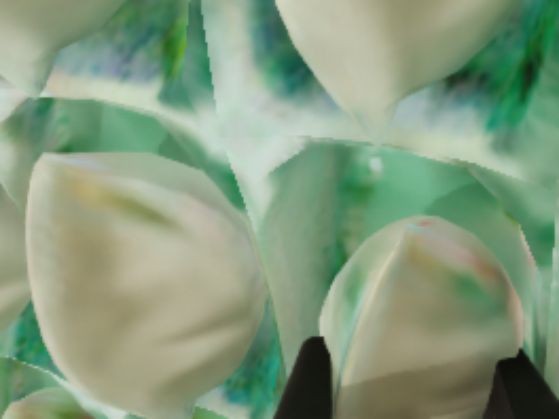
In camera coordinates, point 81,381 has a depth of 13.1cm.
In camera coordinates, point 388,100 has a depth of 9.2cm.
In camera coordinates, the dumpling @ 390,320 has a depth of 10.8cm.
